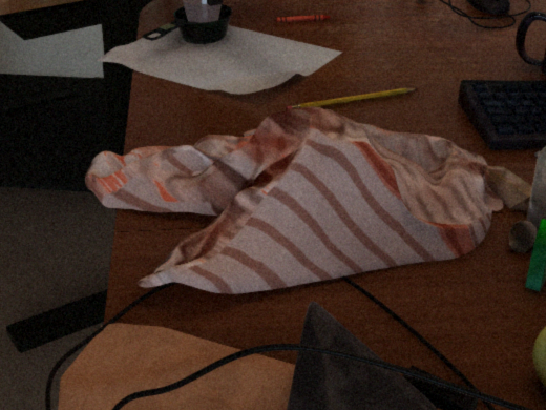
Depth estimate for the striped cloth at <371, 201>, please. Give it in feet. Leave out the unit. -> 2.8
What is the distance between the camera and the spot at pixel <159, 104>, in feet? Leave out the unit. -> 3.8
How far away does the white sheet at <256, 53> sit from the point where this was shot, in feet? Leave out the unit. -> 4.3
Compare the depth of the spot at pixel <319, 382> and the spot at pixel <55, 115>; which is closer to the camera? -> spot at pixel <319, 382>
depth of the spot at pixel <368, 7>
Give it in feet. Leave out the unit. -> 4.9
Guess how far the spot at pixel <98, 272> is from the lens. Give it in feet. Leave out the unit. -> 7.2
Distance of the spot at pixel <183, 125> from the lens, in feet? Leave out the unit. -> 3.6
